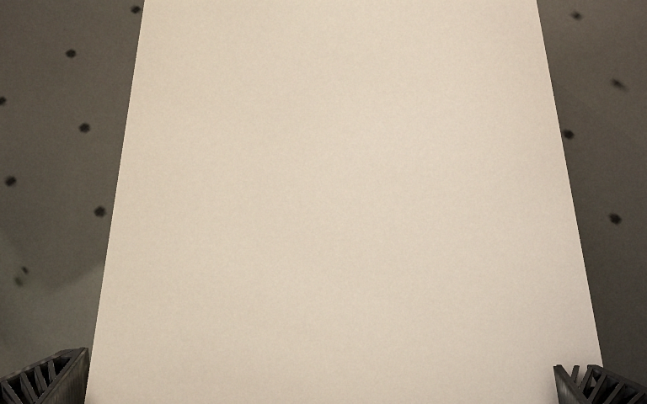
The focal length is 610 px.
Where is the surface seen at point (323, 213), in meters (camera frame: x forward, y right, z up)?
(0.134, 0.000, -0.002)

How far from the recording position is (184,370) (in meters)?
0.120

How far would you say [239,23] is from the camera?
155 millimetres

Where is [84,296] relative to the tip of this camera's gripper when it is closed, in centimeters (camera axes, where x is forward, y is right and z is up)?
(10.2, -10.3, -0.2)

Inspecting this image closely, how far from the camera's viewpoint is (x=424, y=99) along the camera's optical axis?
14.5cm

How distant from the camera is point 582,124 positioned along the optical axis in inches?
11.29

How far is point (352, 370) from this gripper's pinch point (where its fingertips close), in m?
0.031

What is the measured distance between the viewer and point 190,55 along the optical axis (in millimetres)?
150

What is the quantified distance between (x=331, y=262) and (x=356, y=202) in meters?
0.015

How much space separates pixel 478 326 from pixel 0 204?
0.229m

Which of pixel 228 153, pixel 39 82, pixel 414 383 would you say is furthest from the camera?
pixel 39 82

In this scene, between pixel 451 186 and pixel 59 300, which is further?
pixel 59 300

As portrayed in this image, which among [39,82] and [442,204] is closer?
[442,204]

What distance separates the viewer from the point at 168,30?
0.504ft

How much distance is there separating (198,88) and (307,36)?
3.0cm

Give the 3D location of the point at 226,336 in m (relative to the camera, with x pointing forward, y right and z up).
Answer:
(0.123, -0.020, -0.027)

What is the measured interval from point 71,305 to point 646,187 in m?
0.256

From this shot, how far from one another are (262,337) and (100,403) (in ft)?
0.109

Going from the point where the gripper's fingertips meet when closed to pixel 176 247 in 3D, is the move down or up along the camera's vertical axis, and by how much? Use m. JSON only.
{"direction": "up", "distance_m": 0.028}

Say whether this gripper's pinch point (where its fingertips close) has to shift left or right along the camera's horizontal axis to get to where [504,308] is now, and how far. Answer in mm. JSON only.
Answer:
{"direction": "right", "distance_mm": 33}

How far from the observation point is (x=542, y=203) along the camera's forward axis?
135mm

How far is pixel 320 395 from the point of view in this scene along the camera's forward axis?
118mm

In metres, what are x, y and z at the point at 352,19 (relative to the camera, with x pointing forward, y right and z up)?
(0.155, 0.007, 0.047)

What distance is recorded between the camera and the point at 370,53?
15.1 centimetres

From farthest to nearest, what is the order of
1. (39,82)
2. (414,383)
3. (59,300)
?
(39,82), (59,300), (414,383)

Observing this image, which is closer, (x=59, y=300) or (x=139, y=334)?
(x=139, y=334)

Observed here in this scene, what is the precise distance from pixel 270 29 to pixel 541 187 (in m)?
0.076
